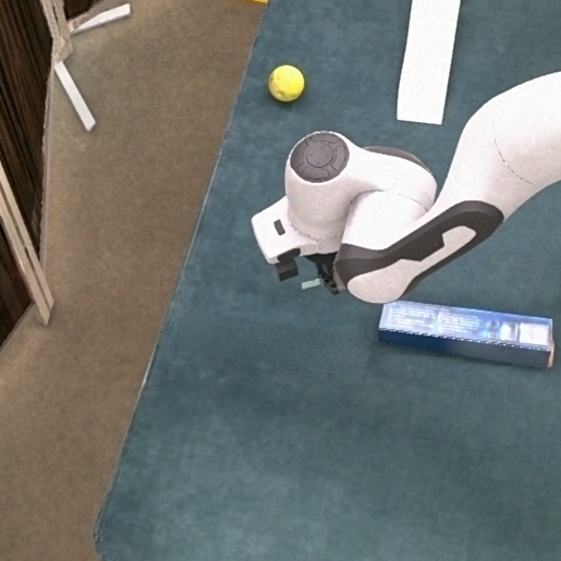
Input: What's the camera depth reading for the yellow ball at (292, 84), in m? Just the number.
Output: 2.45
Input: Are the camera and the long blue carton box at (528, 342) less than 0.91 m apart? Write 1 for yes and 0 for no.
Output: 0
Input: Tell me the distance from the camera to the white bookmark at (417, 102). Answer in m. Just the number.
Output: 2.47
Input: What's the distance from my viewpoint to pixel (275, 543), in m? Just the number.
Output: 2.19
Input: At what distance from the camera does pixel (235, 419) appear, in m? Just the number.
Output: 2.27
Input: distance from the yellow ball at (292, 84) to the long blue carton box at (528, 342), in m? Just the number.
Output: 0.53
